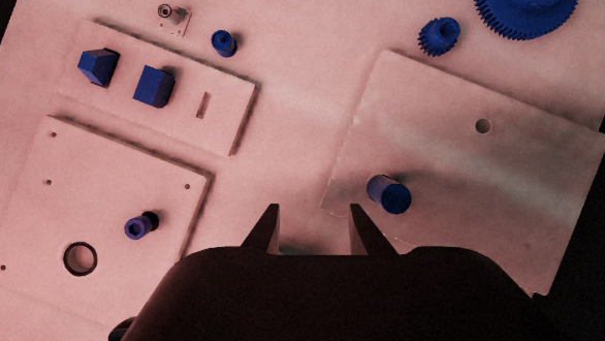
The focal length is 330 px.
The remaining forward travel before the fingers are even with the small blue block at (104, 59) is eight centimetres.
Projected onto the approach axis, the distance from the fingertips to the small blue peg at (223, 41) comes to nine centimetres.
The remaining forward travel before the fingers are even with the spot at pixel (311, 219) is four centimetres.
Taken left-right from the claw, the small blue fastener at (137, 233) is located ten centimetres left.
